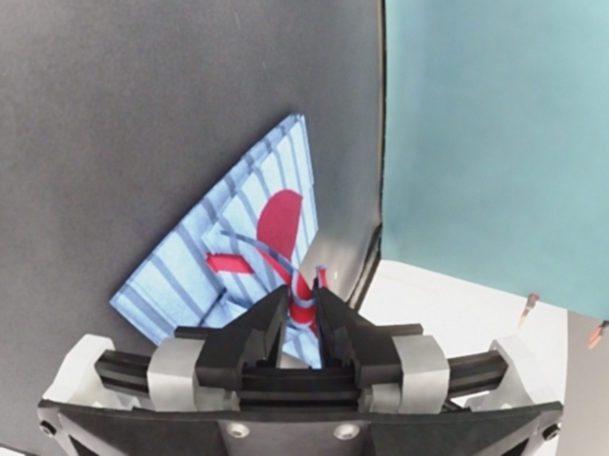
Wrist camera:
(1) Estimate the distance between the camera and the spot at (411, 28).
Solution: 450mm
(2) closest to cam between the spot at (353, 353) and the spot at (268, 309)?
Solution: the spot at (353, 353)
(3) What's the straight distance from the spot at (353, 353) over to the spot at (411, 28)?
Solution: 582mm
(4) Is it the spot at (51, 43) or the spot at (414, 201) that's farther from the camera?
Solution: the spot at (414, 201)
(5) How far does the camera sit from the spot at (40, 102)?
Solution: 85mm
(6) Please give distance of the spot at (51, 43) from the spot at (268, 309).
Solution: 152mm
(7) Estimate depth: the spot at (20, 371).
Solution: 92mm
